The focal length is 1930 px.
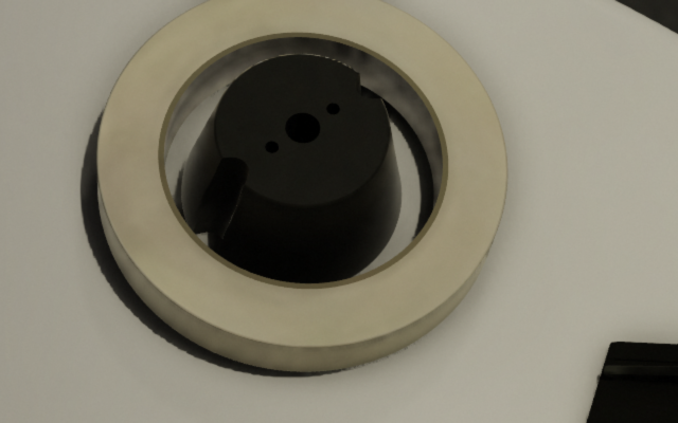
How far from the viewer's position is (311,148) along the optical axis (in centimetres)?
50.8

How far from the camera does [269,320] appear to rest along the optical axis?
1.660 feet

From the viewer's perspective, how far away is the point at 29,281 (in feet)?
1.721

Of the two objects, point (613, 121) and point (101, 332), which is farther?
point (613, 121)

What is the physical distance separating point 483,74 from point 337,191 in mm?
85

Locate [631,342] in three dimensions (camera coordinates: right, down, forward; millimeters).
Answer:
(80, 36, 526)

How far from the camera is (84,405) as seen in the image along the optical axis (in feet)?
1.674

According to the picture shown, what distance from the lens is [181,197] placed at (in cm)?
53.9

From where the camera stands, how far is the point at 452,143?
535 millimetres

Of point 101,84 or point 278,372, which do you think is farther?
point 101,84

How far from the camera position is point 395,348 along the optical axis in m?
0.521

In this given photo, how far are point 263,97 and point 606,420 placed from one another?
4.97 inches

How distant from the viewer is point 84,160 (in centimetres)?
54.3

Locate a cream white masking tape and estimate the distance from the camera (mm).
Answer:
[434, 77], 544 mm

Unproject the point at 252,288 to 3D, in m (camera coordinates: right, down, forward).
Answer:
(-0.023, 0.020, 0.510)

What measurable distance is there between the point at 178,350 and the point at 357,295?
0.051 meters

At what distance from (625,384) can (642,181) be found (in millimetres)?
67

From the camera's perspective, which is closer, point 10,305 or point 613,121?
point 10,305
